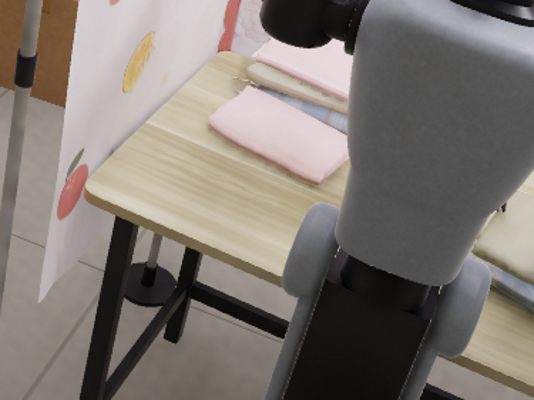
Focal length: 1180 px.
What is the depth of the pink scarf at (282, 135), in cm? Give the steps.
True span ≈ 24.6 cm
Edges: (223, 105), (341, 165)
Apparent span = √((341 - 223)² + (165 - 105)²) = 132 px
Distance from the camera = focal length · true span / apparent span = 1180 · 24.6 / 132 = 219.9 cm
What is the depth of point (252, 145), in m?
2.103
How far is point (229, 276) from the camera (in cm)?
299.3
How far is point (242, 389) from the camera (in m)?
2.683
